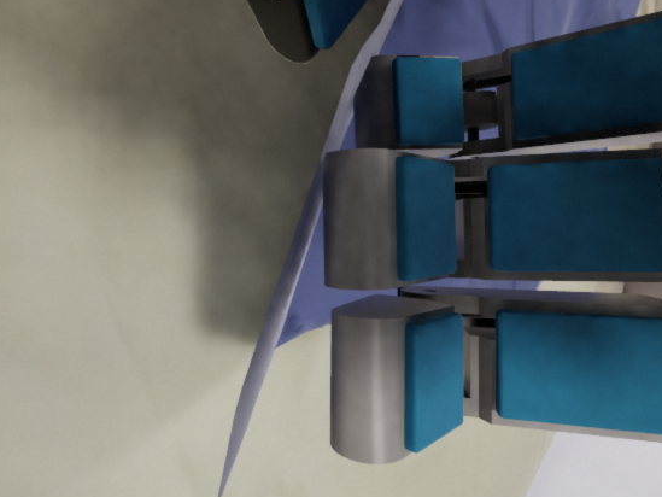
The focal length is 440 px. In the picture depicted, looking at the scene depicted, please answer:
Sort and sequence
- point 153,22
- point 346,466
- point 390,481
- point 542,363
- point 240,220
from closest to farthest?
point 542,363 < point 153,22 < point 240,220 < point 346,466 < point 390,481

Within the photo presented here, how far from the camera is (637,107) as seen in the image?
0.10 meters

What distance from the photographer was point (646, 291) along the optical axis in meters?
1.03

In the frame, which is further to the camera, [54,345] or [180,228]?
[180,228]

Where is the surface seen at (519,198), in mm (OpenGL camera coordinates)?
(38, 11, -94)

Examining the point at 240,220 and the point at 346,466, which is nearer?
the point at 240,220

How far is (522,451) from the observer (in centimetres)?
74.4

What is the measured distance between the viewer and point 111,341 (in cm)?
15.4

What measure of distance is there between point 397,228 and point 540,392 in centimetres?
4.8

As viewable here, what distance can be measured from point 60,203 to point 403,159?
0.11 metres

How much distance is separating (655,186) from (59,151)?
0.483 feet

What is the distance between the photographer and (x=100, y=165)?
0.430 ft

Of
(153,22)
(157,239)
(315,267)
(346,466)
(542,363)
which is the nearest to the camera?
(542,363)

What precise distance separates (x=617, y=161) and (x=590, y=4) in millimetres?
362

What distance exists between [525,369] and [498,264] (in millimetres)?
22

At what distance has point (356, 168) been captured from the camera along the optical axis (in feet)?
0.24

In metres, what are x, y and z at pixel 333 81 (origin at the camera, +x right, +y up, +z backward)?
(0.001, 0.076, -0.193)

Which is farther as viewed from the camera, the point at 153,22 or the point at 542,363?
the point at 153,22

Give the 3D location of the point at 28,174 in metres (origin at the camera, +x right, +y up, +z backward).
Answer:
(-0.088, 0.022, -0.117)

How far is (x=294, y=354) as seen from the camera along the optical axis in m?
0.23

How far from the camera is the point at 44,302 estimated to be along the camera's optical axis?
13.2cm

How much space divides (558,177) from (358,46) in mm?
136

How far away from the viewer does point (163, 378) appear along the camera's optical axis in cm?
17.6
